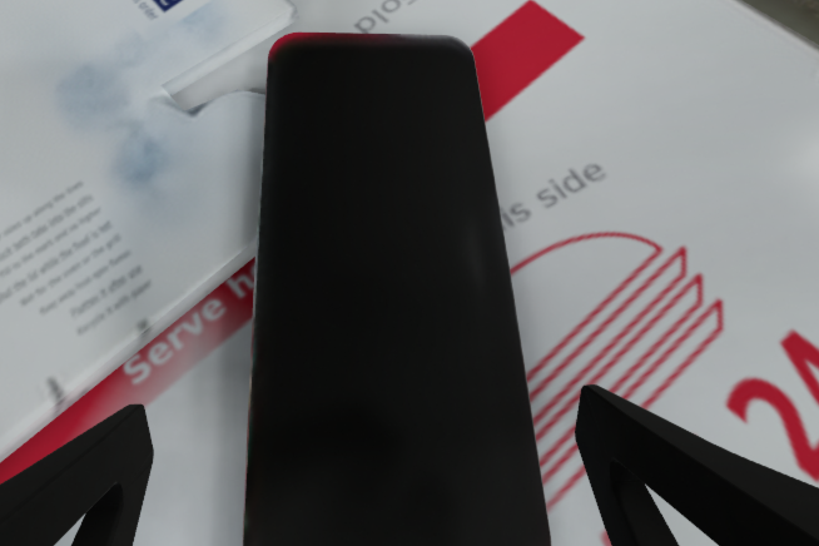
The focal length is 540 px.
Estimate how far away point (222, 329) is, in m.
0.173
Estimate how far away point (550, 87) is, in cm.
19.4
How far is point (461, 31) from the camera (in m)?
0.207
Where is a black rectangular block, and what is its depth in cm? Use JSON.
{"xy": [371, 123], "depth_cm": 18.1}
